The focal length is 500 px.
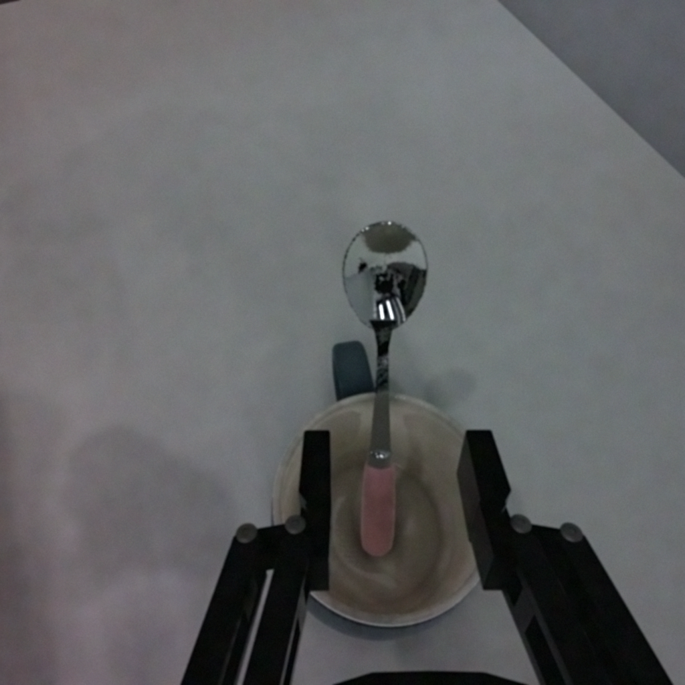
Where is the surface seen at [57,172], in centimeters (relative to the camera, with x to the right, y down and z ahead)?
(-21.1, -12.6, 36.9)

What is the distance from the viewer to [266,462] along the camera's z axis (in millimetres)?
266

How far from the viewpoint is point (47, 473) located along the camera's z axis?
0.865 feet

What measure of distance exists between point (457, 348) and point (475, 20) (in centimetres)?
34.7

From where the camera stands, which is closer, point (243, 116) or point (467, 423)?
point (467, 423)

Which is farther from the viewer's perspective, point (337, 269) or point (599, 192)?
point (599, 192)

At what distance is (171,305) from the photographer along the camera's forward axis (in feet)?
1.028

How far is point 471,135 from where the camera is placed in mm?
387

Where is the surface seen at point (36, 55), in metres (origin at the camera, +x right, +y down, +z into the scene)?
(-0.269, -0.253, 0.436)

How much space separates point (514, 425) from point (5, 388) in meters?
0.292

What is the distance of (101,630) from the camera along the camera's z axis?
9.04 inches

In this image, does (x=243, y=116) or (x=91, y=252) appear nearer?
(x=91, y=252)

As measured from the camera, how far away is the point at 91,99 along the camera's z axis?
40.8cm

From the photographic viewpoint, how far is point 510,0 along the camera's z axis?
48.7 centimetres

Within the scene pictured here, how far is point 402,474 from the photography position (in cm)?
25.5

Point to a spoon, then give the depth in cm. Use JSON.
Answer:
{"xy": [395, 251], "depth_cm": 15.8}

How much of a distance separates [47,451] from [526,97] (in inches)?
16.90

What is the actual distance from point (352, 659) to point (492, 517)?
0.161m
